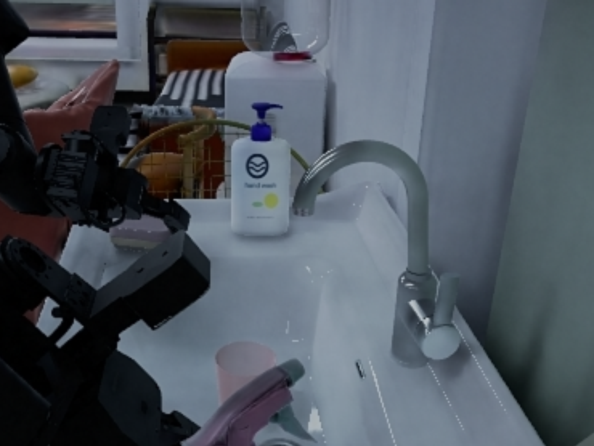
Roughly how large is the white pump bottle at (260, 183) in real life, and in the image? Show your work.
Physical size ≈ 15.4 cm
Edge pixels: (260, 141), (260, 235)
Size in the image = 235 - 141 = 94 px
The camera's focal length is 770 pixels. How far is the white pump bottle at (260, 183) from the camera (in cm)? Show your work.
Distance = focal length · physical size / size in the image = 770 · 15.4 / 94 = 126.1 cm
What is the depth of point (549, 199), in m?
0.942
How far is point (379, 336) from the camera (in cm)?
96.5
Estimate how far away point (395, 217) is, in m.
1.193
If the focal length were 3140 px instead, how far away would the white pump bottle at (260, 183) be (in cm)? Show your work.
Distance = focal length · physical size / size in the image = 3140 · 15.4 / 94 = 514.4 cm
